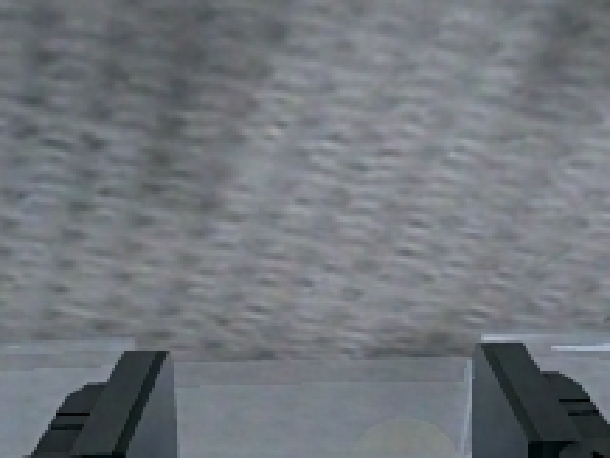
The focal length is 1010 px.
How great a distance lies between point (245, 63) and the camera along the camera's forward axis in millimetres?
169

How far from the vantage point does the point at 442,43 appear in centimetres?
16.7

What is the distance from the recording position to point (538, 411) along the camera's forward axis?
126mm

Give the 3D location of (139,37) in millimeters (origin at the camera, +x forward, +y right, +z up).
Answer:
(165, -27, 31)

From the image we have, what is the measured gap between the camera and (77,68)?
6.66 inches

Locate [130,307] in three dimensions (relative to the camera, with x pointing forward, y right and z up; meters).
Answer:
(0.211, -0.036, -0.016)

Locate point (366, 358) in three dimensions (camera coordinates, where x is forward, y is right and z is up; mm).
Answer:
(223, 14, -28)

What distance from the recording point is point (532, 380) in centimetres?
13.6

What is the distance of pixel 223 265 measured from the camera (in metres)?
0.20

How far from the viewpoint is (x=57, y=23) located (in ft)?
0.54

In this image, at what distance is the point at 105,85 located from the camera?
17.2 centimetres

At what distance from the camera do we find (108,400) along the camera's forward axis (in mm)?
134

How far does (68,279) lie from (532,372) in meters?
0.10
